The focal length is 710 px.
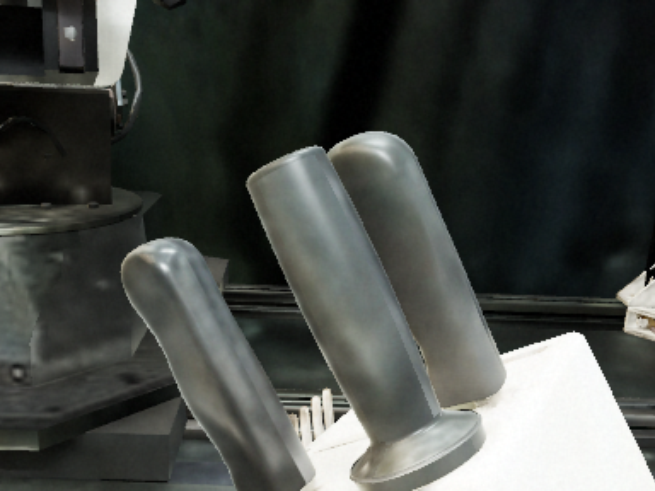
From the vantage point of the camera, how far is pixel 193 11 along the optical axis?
0.521 m

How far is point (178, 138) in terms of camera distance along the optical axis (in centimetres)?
53.7

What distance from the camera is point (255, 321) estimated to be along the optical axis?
0.518m

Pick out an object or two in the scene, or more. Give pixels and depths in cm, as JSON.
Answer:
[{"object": "sharpening steel", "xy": [318, 213], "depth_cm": 11.2}, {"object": "knife", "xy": [198, 321], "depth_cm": 13.1}]

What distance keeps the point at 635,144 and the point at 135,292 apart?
474 millimetres

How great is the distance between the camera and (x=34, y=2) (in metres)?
0.163

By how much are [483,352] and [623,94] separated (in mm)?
440

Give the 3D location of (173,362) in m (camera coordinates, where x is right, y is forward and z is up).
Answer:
(-0.029, 0.135, -0.022)

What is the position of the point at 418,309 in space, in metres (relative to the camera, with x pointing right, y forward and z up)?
(0.017, 0.129, -0.012)

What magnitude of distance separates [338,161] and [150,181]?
452 millimetres

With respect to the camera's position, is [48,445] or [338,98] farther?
[338,98]

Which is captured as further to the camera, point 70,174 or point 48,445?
point 70,174

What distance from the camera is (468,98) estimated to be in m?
0.495

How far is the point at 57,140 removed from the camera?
0.351 meters

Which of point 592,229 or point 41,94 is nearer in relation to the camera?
point 41,94

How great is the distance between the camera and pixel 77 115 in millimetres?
352

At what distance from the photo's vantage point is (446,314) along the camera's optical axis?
12.7cm

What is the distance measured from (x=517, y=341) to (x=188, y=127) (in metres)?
0.290
